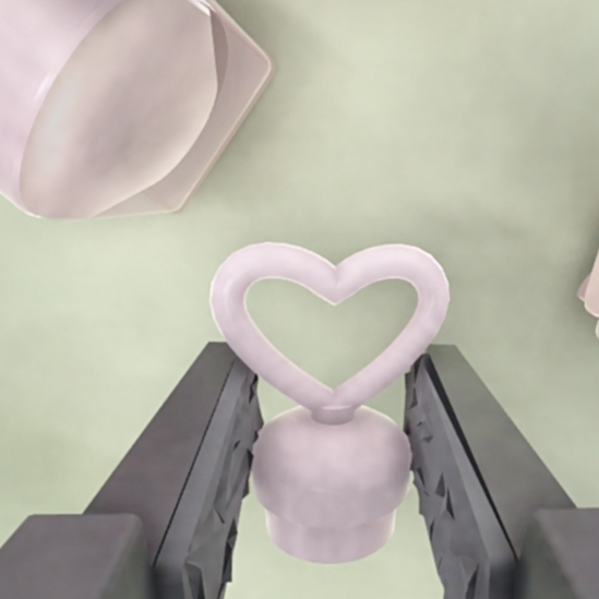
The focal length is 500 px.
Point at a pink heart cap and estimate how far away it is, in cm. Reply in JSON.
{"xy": [321, 484], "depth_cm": 5.9}
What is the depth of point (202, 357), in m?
0.065
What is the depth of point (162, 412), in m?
0.053
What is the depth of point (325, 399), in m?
0.065
